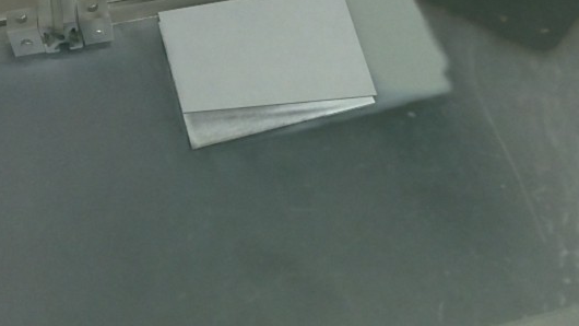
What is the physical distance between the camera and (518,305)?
545mm

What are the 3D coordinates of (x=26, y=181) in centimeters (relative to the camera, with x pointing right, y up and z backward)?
(-19.5, -1.3, -62.3)

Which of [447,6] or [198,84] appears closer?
[198,84]

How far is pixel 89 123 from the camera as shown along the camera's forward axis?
65.7 cm

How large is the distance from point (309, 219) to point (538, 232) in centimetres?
16.5

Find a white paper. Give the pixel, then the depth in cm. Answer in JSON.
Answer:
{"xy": [214, 56], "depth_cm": 69.4}

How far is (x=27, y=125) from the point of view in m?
0.66

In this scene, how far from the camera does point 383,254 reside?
57.4 centimetres

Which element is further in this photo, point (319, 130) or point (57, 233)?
point (319, 130)

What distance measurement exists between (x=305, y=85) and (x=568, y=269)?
25.2 cm

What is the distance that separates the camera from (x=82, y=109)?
666 millimetres

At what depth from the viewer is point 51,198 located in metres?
0.61

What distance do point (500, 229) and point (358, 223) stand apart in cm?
10.3

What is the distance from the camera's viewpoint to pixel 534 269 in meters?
0.56

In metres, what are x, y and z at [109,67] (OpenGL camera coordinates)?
(-0.151, 0.081, -0.695)

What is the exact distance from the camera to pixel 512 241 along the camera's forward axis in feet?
1.89

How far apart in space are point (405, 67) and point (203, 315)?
275mm

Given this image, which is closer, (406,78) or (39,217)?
(39,217)
